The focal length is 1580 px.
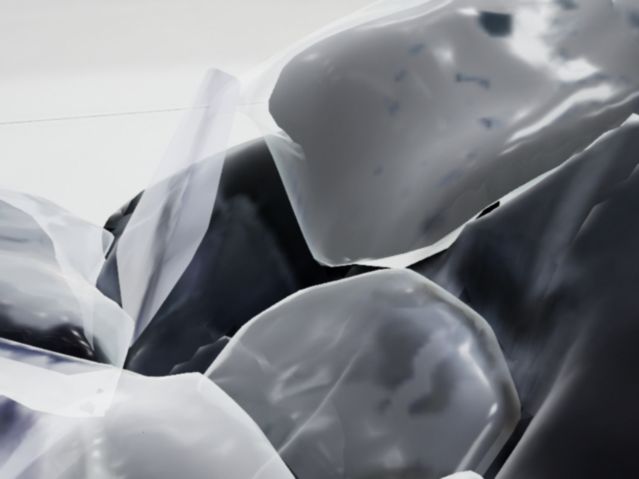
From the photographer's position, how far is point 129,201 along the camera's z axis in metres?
0.484

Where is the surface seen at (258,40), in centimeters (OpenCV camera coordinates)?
(-2.7, -8.7, 68.8)

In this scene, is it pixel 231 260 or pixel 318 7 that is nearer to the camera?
pixel 231 260

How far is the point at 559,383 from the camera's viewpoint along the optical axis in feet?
0.848

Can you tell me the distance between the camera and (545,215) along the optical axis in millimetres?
282

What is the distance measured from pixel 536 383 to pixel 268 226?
0.346ft

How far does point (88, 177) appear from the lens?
56.2 centimetres

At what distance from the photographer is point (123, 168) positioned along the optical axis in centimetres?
57.0

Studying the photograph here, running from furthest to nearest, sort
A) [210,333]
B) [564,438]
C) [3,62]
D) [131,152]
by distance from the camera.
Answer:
[3,62] → [131,152] → [210,333] → [564,438]

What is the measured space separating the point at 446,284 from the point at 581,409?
0.081m

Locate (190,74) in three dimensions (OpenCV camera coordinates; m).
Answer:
(-0.053, -0.068, 0.651)

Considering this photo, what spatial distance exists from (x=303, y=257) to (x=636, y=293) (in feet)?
0.411

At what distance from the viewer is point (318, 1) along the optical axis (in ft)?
2.416

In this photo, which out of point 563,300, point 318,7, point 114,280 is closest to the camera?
point 563,300

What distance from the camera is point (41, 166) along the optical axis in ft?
1.867

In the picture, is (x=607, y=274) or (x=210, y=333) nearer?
(x=607, y=274)

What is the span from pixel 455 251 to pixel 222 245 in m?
0.080

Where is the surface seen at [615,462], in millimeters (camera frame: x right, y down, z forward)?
(43, 32, 227)

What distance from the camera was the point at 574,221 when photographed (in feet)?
0.891

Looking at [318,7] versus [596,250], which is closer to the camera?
[596,250]

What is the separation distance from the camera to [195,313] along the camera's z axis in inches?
14.59

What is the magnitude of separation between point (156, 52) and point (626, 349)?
460mm

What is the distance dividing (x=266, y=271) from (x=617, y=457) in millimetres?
149
